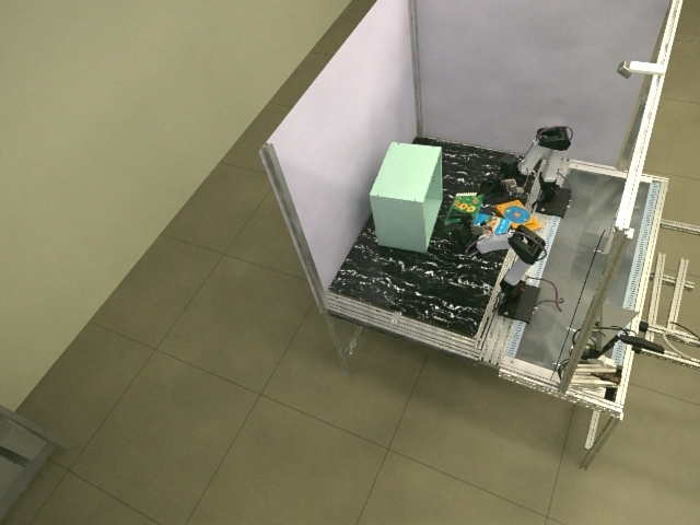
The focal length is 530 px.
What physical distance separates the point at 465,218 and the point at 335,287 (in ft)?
2.22

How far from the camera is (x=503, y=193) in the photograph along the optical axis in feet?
7.80

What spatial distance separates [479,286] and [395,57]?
3.711 ft

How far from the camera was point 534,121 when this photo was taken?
104.02 inches

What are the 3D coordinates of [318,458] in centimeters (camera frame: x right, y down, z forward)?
(-16.3, 102.8, 275.7)

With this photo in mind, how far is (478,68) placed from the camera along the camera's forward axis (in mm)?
2547

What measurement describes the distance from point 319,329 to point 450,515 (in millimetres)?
1258

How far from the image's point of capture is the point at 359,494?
2620 mm

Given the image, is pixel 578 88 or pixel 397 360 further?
pixel 397 360

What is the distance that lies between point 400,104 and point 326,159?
77.2cm

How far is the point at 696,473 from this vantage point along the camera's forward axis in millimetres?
2448

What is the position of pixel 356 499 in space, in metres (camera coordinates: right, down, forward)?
(0.030, 1.174, 2.610)

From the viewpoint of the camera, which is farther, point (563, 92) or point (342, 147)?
point (563, 92)

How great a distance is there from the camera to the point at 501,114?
2.69 meters

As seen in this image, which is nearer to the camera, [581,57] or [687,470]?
[581,57]

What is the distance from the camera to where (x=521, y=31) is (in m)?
2.31

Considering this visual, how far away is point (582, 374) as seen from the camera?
195.1cm
